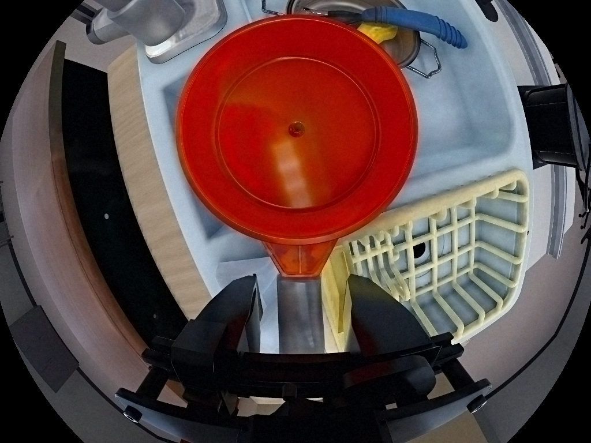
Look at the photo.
3D distance between the blue handled fork at x=432, y=27 and point x=328, y=171:
14 centimeters
measured distance the orange pan at x=306, y=127 to the yellow dish rack at x=335, y=334:
12 centimeters
the yellow dish rack at x=335, y=334 camera distance:
11 centimeters
foreground pick, the orange pan at x=306, y=127 vs point x=487, y=224:
the orange pan at x=306, y=127
point x=201, y=254–point x=487, y=224 distance:
24 centimeters
range to the blue handled fork at x=432, y=27:
8 centimeters
sensor-to-point x=201, y=254 distance:
11 centimeters
range point x=245, y=87 to point x=210, y=288:
11 centimeters
